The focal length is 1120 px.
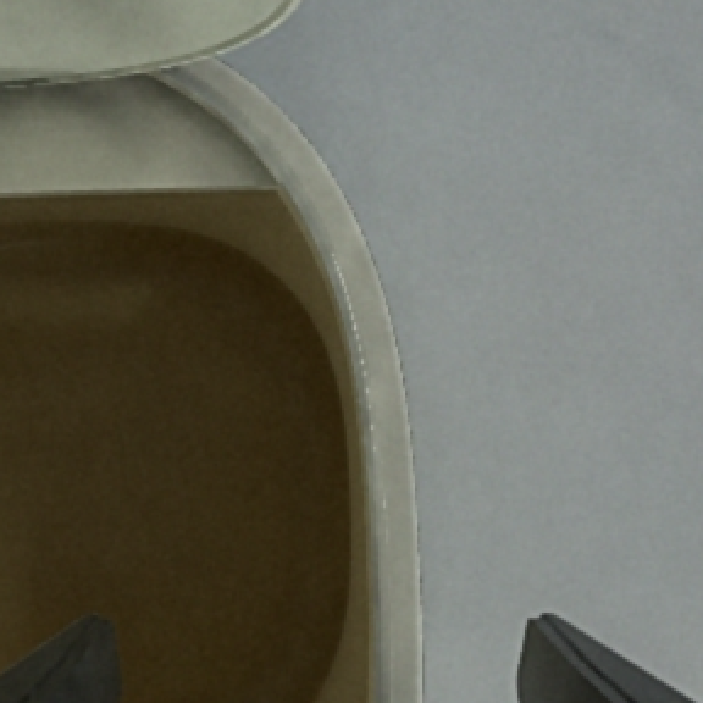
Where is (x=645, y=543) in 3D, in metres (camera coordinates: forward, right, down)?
(0.268, 0.067, 0.043)

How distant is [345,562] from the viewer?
259mm

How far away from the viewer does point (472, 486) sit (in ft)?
0.882

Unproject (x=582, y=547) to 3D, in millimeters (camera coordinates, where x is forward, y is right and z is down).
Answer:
(268, 53, 44)

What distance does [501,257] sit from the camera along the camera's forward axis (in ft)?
0.894

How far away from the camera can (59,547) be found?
0.870ft

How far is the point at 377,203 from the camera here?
27.3 centimetres

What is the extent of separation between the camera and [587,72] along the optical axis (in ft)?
0.904

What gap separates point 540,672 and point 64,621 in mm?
179

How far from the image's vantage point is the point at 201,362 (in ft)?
0.881

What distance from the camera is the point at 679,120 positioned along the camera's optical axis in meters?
0.275

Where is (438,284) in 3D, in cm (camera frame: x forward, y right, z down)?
(27.2, 2.1, -1.7)

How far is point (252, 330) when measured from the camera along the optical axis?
0.882 ft
